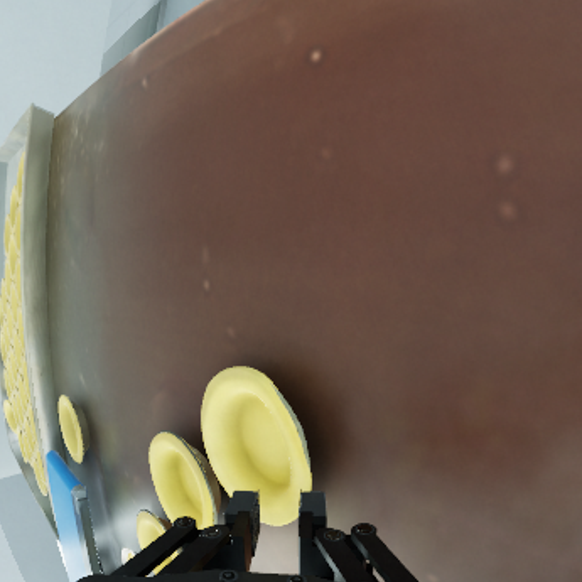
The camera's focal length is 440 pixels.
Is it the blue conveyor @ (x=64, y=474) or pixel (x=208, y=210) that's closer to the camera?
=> pixel (x=208, y=210)
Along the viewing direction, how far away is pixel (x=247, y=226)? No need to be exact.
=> about 21 cm
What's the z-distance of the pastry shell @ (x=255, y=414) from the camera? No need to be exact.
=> about 21 cm
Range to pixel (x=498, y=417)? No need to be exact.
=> about 12 cm
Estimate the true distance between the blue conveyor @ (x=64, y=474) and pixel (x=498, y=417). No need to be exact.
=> about 44 cm
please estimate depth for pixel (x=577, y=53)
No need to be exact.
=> about 10 cm
